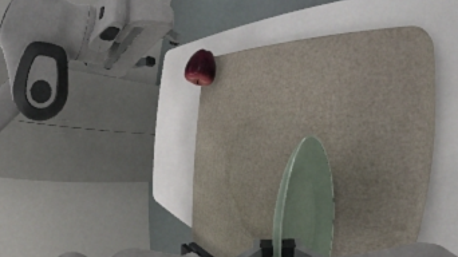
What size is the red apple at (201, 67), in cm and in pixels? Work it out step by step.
Real size: about 7.7 cm
Edges: (195, 85), (207, 50)
Size in the image = sqrt((207 - 195)^2 + (85 - 50)^2) = 37 px
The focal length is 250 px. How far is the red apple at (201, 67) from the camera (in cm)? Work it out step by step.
Depth = focal length * real size / size in the image = 250 * 7.7 / 37 = 52.0 cm
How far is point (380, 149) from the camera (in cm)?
28.3
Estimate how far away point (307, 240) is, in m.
0.241
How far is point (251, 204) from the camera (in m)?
0.411
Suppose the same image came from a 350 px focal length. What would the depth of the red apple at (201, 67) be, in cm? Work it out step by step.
Depth = focal length * real size / size in the image = 350 * 7.7 / 37 = 72.8 cm
